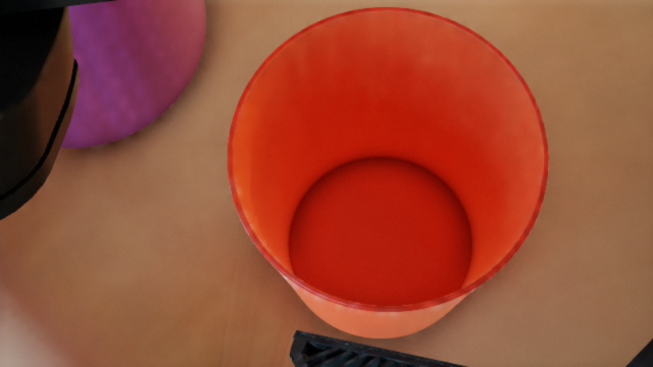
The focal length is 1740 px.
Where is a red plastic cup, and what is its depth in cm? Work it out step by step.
Location: (447, 172)
Edges: (285, 41), (490, 277)
Size in the image = sqrt((490 - 285)^2 + (277 - 41)^2) = 313 px
True size ≈ 7.8 cm
Depth = focal length * true size / size in the image = 1740 * 7.8 / 313 = 43.4 cm
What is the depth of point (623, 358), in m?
0.475
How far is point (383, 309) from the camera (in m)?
0.396
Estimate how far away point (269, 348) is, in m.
0.476
